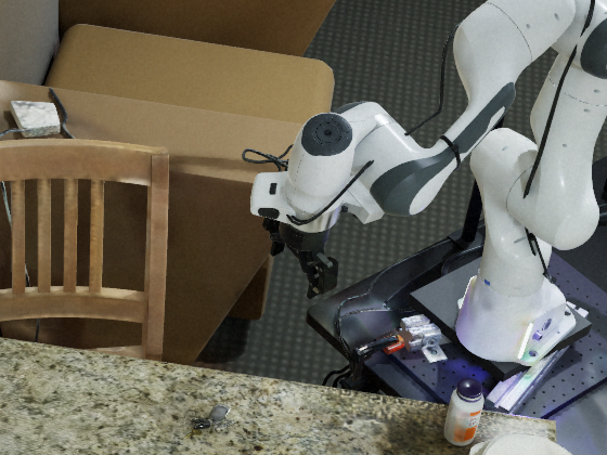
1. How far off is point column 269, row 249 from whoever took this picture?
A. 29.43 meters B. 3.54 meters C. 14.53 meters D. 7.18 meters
B
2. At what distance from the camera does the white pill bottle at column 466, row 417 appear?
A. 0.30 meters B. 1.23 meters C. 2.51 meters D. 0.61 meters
C
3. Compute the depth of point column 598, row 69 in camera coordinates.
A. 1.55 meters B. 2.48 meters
B
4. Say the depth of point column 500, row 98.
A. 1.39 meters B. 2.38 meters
B
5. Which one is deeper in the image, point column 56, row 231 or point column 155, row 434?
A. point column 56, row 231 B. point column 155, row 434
A
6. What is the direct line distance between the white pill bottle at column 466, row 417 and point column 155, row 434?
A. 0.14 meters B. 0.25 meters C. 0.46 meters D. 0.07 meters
C
